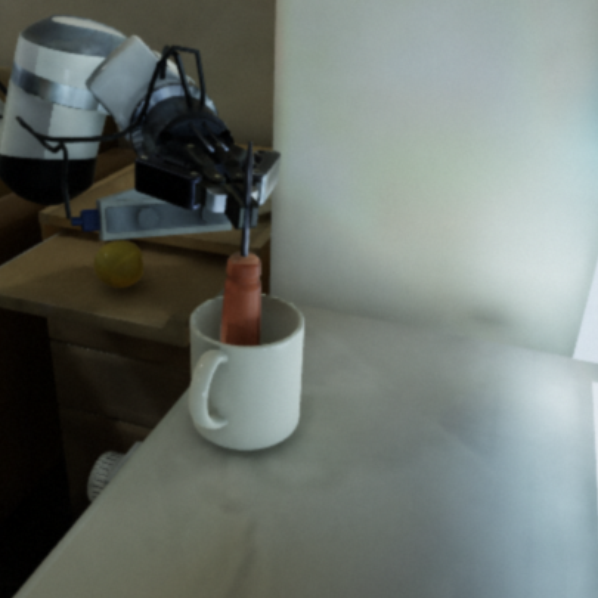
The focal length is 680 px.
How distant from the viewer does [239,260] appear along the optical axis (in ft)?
1.68

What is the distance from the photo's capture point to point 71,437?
1.31 m

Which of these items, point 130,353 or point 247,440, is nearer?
point 247,440

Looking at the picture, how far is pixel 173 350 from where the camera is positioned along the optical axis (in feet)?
3.74

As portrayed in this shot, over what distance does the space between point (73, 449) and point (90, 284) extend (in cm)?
47.9

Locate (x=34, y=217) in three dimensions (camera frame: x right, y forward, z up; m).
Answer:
(-0.495, 1.242, 0.151)

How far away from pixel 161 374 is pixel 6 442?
37.0cm

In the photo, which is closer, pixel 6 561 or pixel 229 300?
pixel 229 300

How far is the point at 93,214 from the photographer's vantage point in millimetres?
632

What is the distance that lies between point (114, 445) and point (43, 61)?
0.84m

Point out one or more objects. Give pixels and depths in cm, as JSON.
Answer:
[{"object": "red screwdriver", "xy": [234, 328], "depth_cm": 53.1}, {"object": "yellow lemon", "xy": [111, 260], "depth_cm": 93.7}, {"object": "white mug", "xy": [260, 380], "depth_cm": 52.2}]

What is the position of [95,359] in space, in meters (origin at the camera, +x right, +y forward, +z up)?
(-0.366, 1.202, -0.107)

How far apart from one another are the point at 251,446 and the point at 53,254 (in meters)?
0.66

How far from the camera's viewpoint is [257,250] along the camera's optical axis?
3.378ft

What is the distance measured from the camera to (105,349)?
1.18 m

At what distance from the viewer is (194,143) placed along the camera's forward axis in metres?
0.58

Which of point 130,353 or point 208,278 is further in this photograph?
point 130,353

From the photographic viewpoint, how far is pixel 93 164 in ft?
2.26
